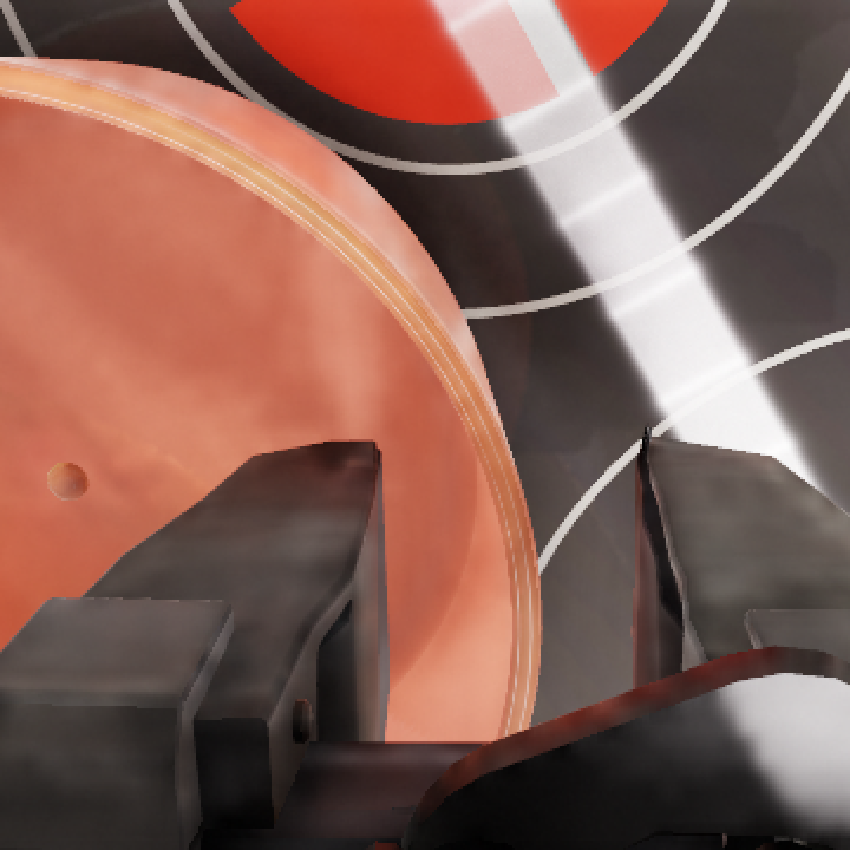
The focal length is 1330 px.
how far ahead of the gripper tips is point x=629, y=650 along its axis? Approx. 1.1in
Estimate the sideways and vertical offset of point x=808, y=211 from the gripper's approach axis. 1.2in right; 0.9in up
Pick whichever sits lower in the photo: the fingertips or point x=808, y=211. The fingertips
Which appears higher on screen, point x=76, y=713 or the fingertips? The fingertips
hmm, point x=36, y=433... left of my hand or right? Left
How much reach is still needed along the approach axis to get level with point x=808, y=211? Approx. 1.1in
